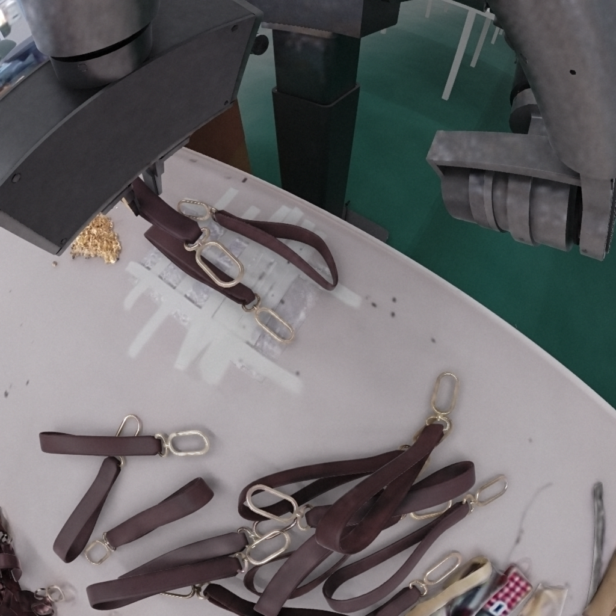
Q1. How far from the camera would you say the brown loop strap at pixel 188,496 is? Reply in plain English.
A1. Approximately 0.203 m.

Q2. Say the depth of the surface at 110,68. Reply in plain English.
A2. It's about 0.068 m away.

Q3. Guess how far the surface at 21,197 is from the lens. Reply in plain English.
A3. The depth is 0.075 m.

Q4. Which one is deeper in the image, the surface at 370,524 or the surface at 91,86? Reply in plain English.
A4. The surface at 370,524 sits farther back.

Q5. What's the distance to the surface at 154,80 from the camera position? Reply in plain English.
A5. The surface at 154,80 sits about 0.092 m away.

Q6. Looking at this photo, what's the depth of the surface at 180,138? Reply in plain English.
A6. Close to 0.157 m.

